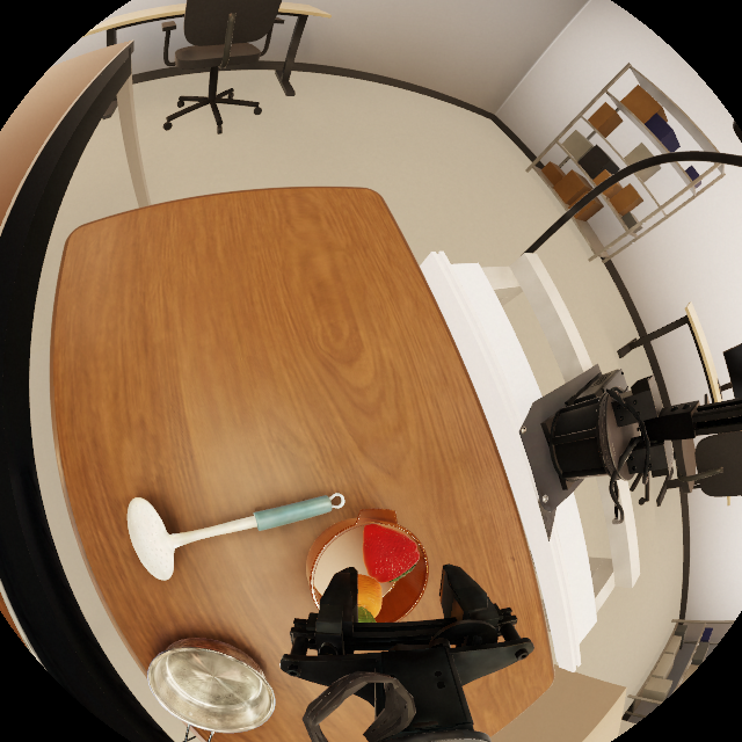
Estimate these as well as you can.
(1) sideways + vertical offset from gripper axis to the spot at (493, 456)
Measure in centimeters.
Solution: The offset is 10.8 cm to the right and 4.0 cm up.
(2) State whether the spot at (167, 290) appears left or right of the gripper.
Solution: Left.
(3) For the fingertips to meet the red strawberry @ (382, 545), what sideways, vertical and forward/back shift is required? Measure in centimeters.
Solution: Approximately 0.8 cm to the left, 0.5 cm up and 3.8 cm forward.
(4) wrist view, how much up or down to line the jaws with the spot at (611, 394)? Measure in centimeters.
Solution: That's 10.0 cm up, gripper frame.
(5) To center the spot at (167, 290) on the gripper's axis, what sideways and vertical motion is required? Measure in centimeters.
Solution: The sideways and vertical offset from the gripper's axis to the spot at (167, 290) is 19.4 cm to the left and 19.2 cm up.
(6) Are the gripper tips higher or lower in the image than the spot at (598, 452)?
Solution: In the image, the gripper tips appear lower than the spot at (598, 452).
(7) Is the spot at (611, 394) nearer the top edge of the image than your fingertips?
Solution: Yes.
